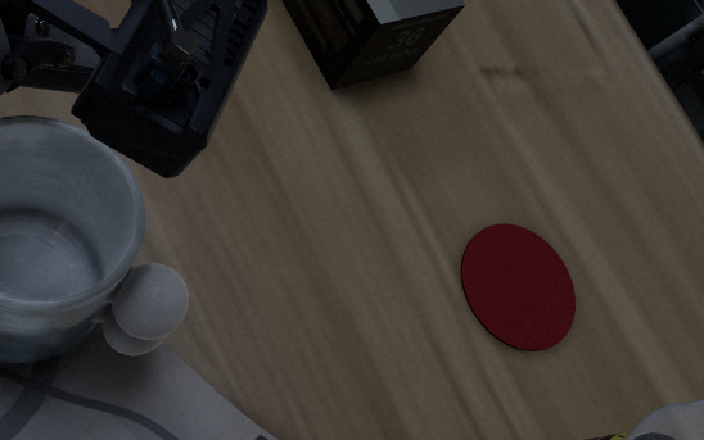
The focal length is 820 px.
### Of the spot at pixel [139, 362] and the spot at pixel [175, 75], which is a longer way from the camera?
The spot at pixel [139, 362]

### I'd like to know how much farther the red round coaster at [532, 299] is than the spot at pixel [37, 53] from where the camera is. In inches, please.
9.7 in

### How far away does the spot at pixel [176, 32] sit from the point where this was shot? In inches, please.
8.7 in

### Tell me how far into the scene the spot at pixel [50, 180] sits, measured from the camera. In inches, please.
15.9 in

